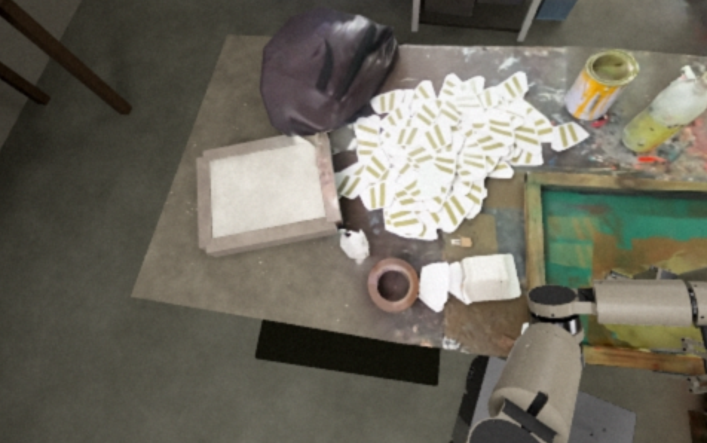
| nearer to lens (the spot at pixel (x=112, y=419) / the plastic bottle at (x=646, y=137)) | The plastic bottle at (x=646, y=137) |
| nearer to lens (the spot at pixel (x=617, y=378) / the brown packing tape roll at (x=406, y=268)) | The brown packing tape roll at (x=406, y=268) |
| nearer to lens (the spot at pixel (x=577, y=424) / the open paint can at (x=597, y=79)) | The open paint can at (x=597, y=79) |
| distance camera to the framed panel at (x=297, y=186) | 0.937 m |
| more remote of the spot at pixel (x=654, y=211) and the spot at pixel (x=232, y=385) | The spot at pixel (x=232, y=385) |
